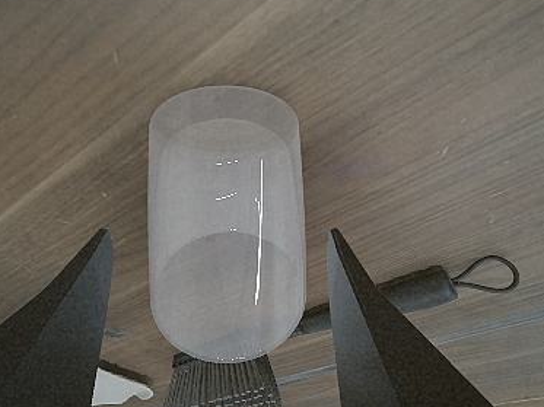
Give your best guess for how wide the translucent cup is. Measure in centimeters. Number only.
6.4
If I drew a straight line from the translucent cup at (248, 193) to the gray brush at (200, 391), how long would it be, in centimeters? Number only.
30.5
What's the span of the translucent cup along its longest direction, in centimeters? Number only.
12.2
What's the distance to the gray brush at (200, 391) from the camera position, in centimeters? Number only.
35.3
